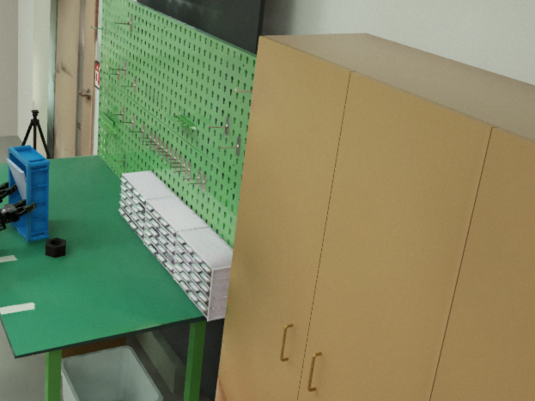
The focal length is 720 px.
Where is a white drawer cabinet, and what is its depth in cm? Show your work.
Pixel: (138, 191)
Edge pixels: (125, 219), (156, 175)
Span in pixels = sqrt((156 - 125)^2 + (219 - 175)^2) = 54 px
Actual span ≈ 26.1 cm
Depth = focal length * actual span / span in pixels = 720 * 26.1 / 54 = 348.0 cm
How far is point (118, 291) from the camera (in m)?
2.897
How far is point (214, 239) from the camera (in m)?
2.917
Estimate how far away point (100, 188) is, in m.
3.884
